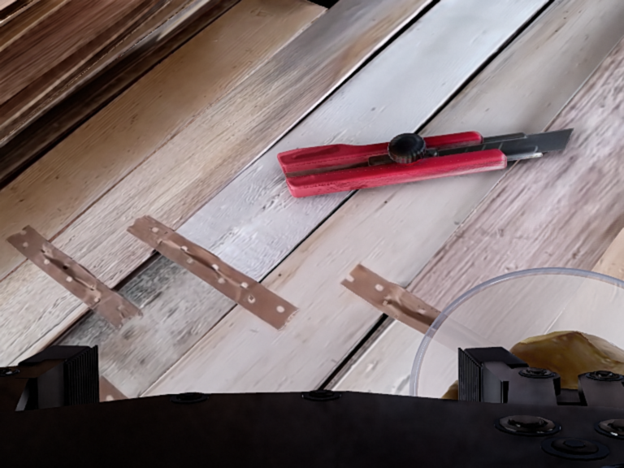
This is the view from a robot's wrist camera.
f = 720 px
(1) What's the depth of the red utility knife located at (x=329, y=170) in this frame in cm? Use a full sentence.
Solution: The distance between the camera and the red utility knife located at (x=329, y=170) comes out to 46.4 cm.
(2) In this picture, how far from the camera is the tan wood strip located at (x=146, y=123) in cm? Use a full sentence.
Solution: In this image, the depth of the tan wood strip located at (x=146, y=123) is roughly 54.2 cm.
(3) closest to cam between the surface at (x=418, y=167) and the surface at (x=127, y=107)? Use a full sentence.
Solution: The nearer to the camera, of the surface at (x=418, y=167) and the surface at (x=127, y=107), is the surface at (x=418, y=167).
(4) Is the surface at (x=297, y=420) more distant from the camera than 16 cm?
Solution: No
